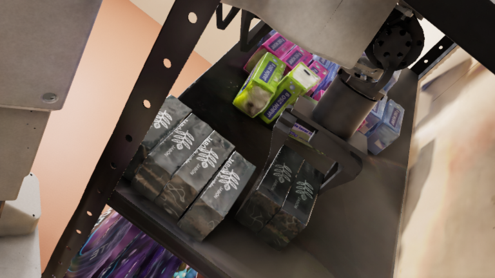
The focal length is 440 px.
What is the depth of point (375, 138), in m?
0.82
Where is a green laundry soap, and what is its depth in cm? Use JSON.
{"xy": [249, 98], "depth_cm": 69.4}
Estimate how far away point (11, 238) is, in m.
1.67
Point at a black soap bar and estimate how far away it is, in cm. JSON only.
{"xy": [214, 212], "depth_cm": 47.9}
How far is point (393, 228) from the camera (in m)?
0.73
